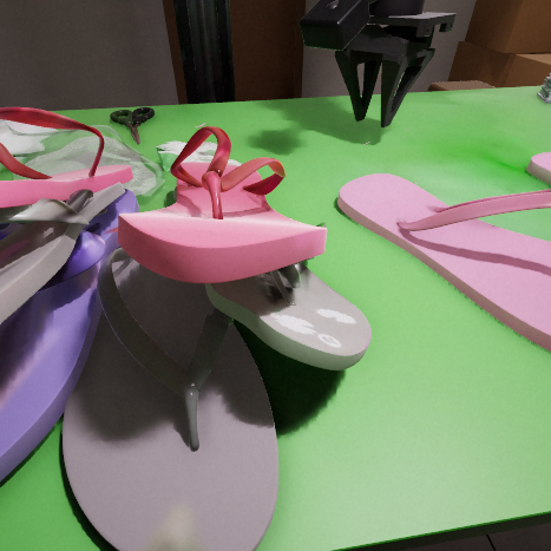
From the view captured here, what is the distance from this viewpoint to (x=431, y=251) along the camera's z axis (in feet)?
0.796

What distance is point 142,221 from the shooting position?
0.373 feet

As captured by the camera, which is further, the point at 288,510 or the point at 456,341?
the point at 456,341

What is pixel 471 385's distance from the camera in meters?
0.175

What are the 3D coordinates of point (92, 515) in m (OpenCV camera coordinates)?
(-0.065, 0.085, 0.125)

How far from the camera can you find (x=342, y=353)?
131mm

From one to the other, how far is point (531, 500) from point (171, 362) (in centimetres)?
14.9

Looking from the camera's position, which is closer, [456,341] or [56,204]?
[56,204]

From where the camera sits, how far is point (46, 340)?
0.173 metres

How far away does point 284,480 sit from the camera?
14.2cm

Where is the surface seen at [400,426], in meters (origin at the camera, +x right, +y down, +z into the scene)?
(0.055, 0.067, 0.160)

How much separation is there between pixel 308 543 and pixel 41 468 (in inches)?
4.33

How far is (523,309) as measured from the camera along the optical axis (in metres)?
0.201

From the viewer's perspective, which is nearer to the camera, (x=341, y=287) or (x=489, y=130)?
(x=341, y=287)

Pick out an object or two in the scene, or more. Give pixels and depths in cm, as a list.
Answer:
- scissors (132, 117): 47.3 cm
- grey flip flop (32, 253): 14.4 cm
- pink flip flop (227, 228): 11.6 cm

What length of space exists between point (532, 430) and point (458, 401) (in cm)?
3.0

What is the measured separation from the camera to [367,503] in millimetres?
137

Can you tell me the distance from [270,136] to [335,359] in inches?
14.50
